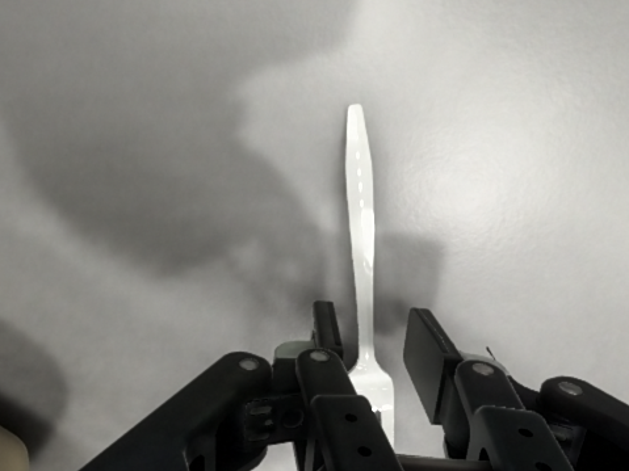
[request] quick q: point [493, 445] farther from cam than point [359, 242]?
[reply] no
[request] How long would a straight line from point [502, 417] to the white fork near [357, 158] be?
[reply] 9.2 cm
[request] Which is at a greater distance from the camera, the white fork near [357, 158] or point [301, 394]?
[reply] the white fork near [357, 158]
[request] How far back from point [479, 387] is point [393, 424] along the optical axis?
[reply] 7.8 cm
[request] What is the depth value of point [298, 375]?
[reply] 11.6 cm
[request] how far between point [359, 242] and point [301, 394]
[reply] 6.4 cm
